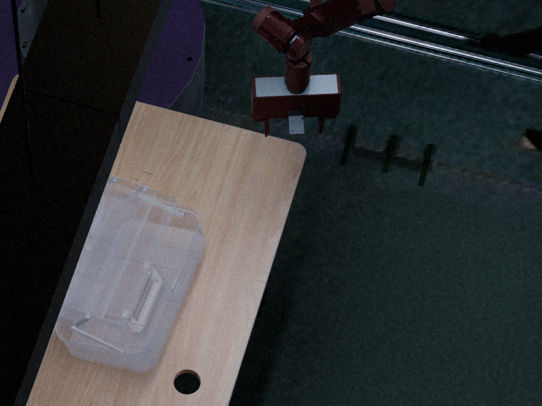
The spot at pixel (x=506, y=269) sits 5.34 m from the camera.
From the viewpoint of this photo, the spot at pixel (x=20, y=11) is 5.24 m away.
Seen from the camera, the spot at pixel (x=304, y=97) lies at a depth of 4.49 m.
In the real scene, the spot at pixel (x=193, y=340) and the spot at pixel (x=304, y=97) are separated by 0.50 m, point to point.
